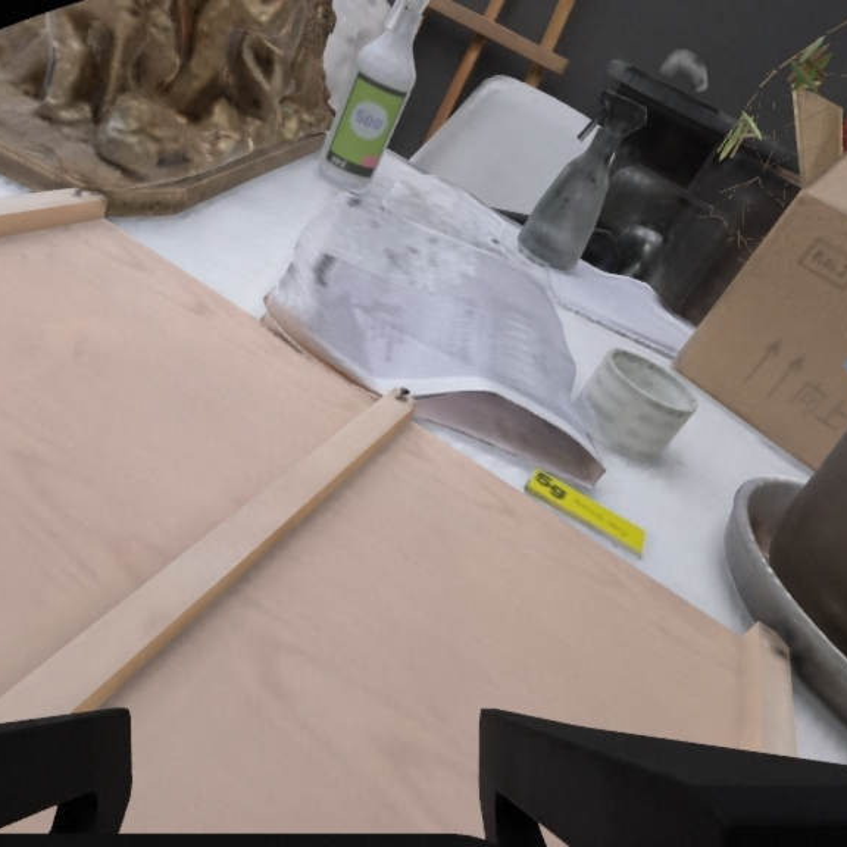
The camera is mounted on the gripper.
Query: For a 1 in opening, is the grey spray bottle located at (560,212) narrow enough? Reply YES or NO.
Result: NO
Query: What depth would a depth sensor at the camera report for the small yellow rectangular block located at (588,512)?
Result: ~19.8 in
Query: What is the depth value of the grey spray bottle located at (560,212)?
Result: ~35.4 in
